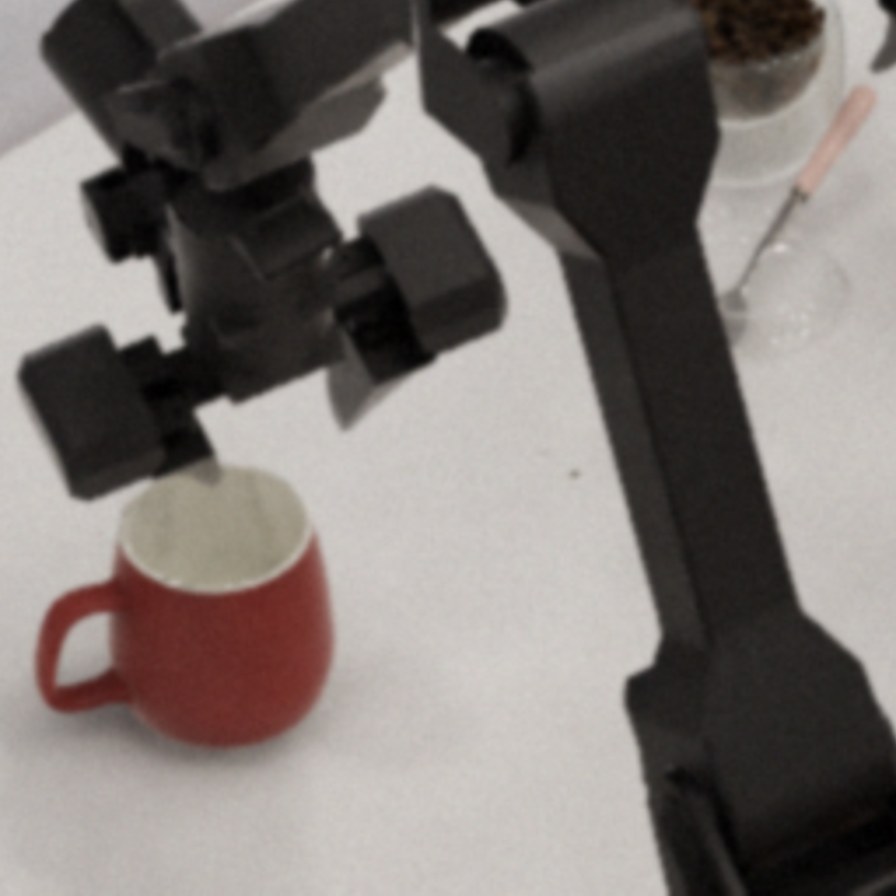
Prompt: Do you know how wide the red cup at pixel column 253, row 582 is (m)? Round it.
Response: 0.1

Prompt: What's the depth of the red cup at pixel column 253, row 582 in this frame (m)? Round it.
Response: 3.0

